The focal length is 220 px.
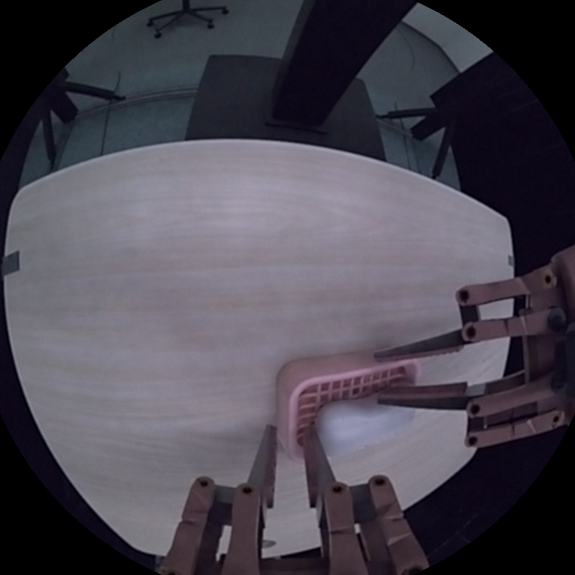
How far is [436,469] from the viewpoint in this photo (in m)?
0.237

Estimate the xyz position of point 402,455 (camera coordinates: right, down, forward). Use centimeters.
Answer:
(15.6, 22.7, 20.1)

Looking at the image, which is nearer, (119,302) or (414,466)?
(119,302)

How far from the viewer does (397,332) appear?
0.599 feet

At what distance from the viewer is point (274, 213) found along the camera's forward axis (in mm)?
151

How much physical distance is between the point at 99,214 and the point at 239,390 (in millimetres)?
177

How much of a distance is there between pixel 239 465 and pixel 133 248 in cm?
20.4

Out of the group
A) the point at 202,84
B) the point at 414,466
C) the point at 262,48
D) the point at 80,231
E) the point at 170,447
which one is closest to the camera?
the point at 80,231

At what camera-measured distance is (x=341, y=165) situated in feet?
0.540

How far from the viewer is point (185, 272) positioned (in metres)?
0.137

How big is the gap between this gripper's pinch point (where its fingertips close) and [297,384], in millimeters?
40

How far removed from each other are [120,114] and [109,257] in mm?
1143

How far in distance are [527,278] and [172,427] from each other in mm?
250

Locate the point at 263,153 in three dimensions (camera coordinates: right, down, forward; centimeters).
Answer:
(-1.9, -10.6, 14.8)

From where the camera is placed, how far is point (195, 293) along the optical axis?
0.140m

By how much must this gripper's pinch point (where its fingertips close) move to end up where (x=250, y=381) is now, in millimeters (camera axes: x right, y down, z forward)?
(-30, -30, 31)

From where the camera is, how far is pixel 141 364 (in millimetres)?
129

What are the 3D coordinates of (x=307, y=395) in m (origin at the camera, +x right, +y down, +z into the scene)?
(0.014, 0.079, 0.143)

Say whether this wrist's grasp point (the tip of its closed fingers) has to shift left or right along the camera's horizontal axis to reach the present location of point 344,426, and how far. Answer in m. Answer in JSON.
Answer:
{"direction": "right", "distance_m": 0.036}

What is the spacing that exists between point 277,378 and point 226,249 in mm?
101

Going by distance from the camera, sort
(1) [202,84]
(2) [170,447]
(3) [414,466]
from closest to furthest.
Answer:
(2) [170,447]
(3) [414,466]
(1) [202,84]

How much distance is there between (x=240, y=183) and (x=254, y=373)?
5.57 inches

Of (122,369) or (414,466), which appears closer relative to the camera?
(122,369)

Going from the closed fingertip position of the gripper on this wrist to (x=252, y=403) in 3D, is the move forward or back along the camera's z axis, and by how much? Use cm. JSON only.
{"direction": "forward", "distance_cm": 3.2}

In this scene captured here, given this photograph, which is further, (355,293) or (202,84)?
(202,84)

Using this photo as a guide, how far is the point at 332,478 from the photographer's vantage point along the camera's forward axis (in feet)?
0.228

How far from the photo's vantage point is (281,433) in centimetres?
14.3
